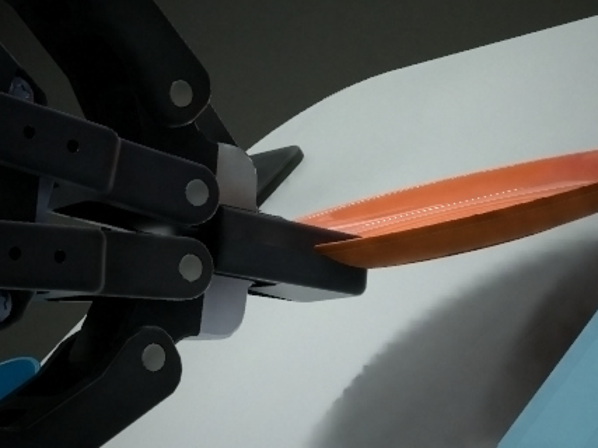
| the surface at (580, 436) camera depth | 21.6 centimeters |
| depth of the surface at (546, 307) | 48.1 centimeters |
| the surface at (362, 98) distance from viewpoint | 68.4 centimeters |
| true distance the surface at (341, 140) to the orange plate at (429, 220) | 18.4 centimeters |
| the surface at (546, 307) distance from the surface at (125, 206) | 12.5 centimeters |
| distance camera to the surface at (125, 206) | 39.5 centimeters |
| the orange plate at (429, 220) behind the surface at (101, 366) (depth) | 9.0 centimeters |
